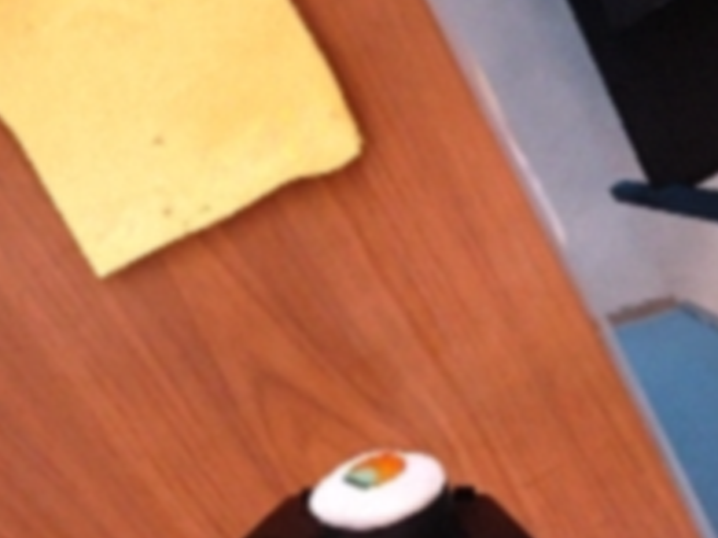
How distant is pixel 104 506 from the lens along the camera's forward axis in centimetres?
23.3

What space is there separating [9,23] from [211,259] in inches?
3.51

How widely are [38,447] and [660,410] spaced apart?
0.613 m

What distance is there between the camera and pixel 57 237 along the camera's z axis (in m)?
0.214

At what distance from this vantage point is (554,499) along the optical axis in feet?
0.693

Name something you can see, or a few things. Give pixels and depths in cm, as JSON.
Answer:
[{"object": "yellow cloth", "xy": [79, 20], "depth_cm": 19.1}]

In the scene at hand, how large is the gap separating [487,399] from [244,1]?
155 mm

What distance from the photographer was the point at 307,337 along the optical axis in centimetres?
21.0

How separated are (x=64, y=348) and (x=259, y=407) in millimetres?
76

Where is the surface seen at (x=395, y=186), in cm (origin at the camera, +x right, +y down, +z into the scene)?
(1.5, -2.6, 19.8)

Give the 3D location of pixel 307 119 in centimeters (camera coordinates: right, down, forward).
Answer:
(-1.3, -4.4, 18.6)

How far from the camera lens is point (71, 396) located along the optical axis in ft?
0.738

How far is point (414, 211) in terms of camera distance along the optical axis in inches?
7.81

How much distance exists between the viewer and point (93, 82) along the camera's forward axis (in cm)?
19.4

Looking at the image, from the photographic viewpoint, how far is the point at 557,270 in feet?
0.644
